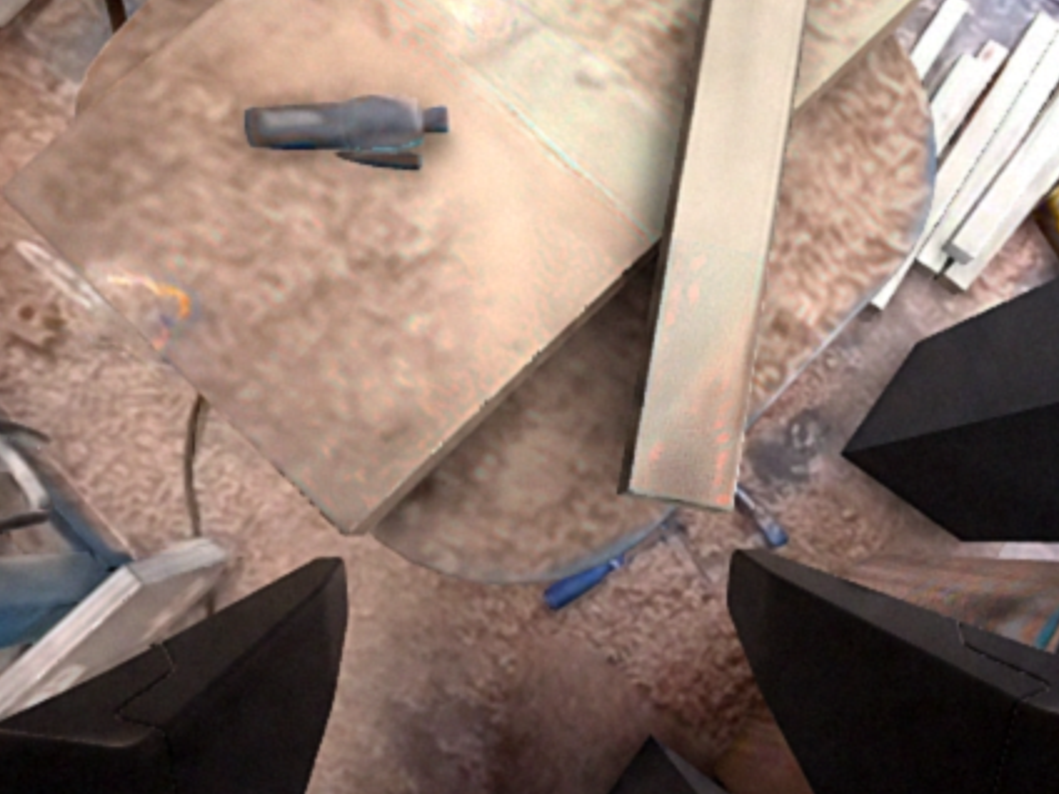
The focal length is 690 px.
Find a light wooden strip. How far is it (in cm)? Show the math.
Pixel: (730, 178)
Endpoints: (692, 64), (796, 81)
Span in the image = √((796 - 692)² + (81 - 64)²) = 105 px
Real span ≈ 2.9 cm
Distance from the camera = focal length × real span / span in the image = 690 × 2.9 / 105 = 19.1 cm
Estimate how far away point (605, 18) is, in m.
0.212
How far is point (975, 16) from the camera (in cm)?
73.8
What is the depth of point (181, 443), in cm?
65.1
